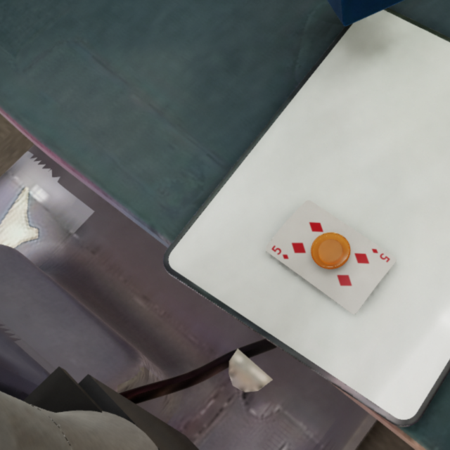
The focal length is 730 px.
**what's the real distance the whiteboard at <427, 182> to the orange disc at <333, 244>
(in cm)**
around 9.5 centimetres

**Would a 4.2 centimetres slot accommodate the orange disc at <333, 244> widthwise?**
yes

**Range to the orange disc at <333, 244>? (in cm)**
around 55.1 centimetres

